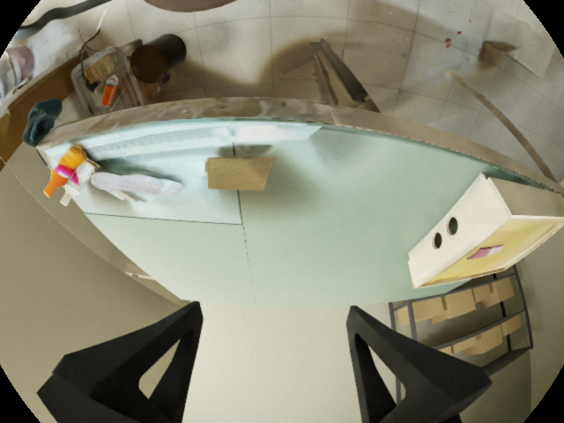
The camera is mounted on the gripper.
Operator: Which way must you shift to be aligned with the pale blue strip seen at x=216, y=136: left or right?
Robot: The pale blue strip seen at x=216, y=136? left.
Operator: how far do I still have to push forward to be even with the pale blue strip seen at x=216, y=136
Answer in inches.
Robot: 3.8 in more.
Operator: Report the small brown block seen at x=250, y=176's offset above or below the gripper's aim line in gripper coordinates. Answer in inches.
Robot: The up/down offset of the small brown block seen at x=250, y=176 from the tool axis, in gripper coordinates, is 2.0 in up.
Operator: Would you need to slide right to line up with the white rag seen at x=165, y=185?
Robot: No.
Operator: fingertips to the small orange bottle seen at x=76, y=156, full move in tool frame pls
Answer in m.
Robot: Go 0.214 m left, 0.090 m up and 0.084 m forward.
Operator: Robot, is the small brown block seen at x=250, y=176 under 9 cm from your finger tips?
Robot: No.
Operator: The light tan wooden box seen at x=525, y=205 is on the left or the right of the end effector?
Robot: Right, judging by the image.
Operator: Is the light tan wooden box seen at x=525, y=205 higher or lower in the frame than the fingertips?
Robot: The light tan wooden box seen at x=525, y=205 is higher in the frame.
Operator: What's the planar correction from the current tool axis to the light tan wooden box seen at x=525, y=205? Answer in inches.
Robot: The sideways and vertical offset from the gripper's axis to the light tan wooden box seen at x=525, y=205 is 11.7 in right and 1.7 in up.
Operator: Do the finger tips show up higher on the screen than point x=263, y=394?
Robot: Yes.
